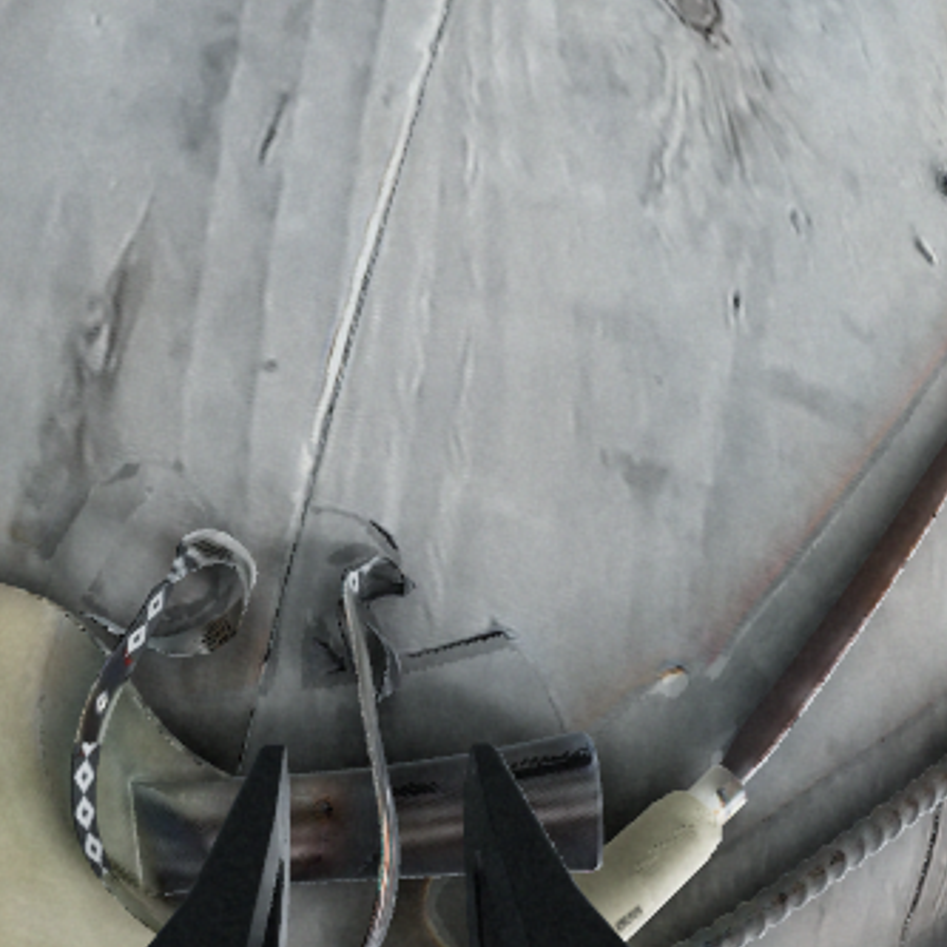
How far to the side of the end effector does the surface at <103, 521> lie? -> left: 69 mm
Is the gap between the fingertips and the file @ <669, 831> smaller than 200 mm? -> yes
how far r the fingers from the surface at <470, 112> -> 202 mm
What lateral offset do the fingertips have to make up to be aligned with the surface at <328, 92>? -> left: 11 mm
How far does the arm still need to advance before the fingertips are even with the surface at <328, 92>? -> 198 mm
How far ahead of the fingertips, along the approach axis, is the surface at <103, 521>? -> 101 mm
